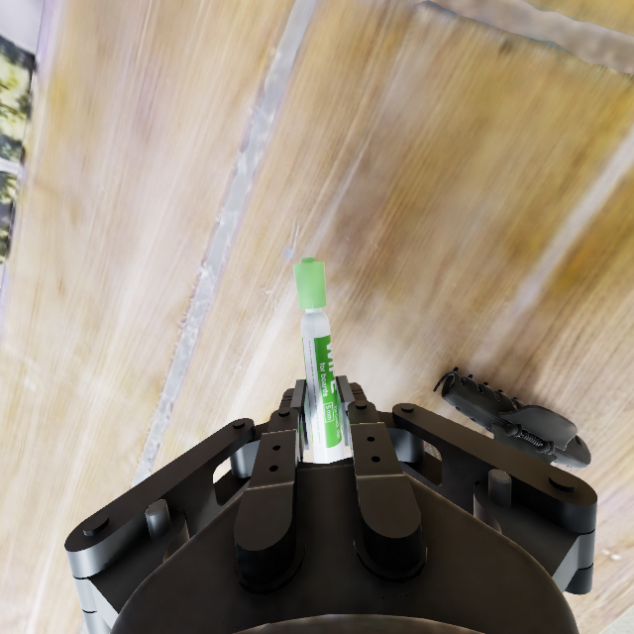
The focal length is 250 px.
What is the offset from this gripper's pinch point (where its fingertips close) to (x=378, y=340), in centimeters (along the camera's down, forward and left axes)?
(-2.6, 8.3, -5.3)

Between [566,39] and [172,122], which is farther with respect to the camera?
[172,122]

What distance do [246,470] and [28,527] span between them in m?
0.575

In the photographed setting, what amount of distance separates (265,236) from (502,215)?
0.196 meters

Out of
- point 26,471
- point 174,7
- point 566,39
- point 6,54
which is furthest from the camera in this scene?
point 26,471

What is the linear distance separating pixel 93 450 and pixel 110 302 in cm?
20.5

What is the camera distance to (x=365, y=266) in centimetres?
22.4

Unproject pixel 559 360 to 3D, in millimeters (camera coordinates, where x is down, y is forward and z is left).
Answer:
(34, 203, -193)

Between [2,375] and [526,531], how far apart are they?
0.565 m

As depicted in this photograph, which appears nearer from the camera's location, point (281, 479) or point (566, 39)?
point (281, 479)

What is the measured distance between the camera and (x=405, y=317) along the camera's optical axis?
22.3 centimetres

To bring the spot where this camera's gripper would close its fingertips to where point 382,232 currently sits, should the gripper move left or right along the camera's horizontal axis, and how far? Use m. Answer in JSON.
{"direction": "right", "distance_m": 0.053}

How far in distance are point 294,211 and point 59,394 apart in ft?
1.266

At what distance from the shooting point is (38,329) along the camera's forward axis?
32.2cm

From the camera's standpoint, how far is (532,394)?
211 millimetres

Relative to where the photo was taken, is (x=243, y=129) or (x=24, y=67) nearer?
(x=243, y=129)

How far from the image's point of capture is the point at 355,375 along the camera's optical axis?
242mm

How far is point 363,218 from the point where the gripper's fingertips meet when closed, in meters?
0.153

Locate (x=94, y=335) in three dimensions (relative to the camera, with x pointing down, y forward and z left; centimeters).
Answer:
(2.2, 30.4, 26.5)

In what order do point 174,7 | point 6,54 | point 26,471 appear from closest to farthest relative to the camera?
point 174,7 → point 6,54 → point 26,471

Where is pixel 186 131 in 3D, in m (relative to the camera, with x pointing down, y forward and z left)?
(-0.175, 0.240, 0.123)

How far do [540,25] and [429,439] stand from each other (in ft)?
0.920

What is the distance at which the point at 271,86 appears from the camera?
0.217 metres

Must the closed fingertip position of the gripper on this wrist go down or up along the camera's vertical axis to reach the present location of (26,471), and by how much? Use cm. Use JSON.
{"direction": "down", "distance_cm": 17.8}

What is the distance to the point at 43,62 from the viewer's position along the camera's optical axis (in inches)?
10.28

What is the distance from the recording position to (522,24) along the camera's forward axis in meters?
0.176

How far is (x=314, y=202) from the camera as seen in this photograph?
0.737 feet
